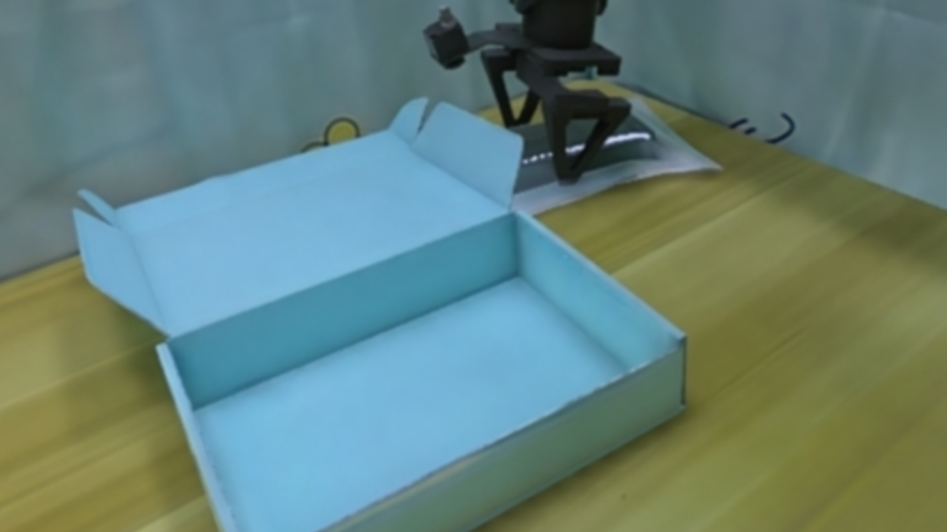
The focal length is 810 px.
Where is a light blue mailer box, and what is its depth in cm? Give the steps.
Position in the image: (324, 447)
Opposite edges: (178, 414), (557, 237)
Size in the image = sqrt((557 - 178)^2 + (414 - 237)^2) = 418 px
True size: about 22.8 cm
Depth = focal length * true size / size in the image = 810 * 22.8 / 418 = 44.2 cm
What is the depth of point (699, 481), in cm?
38.2
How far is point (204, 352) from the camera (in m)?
0.432
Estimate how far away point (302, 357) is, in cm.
46.6
